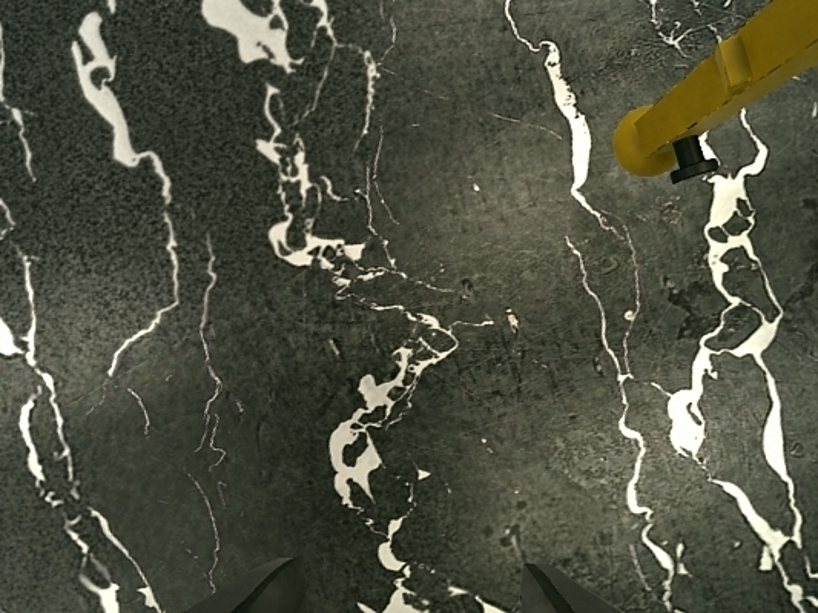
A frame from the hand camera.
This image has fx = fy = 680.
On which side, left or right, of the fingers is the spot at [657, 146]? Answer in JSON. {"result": "right"}
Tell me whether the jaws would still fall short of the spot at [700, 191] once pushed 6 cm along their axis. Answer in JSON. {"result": true}
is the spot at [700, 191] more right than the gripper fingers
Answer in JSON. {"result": true}
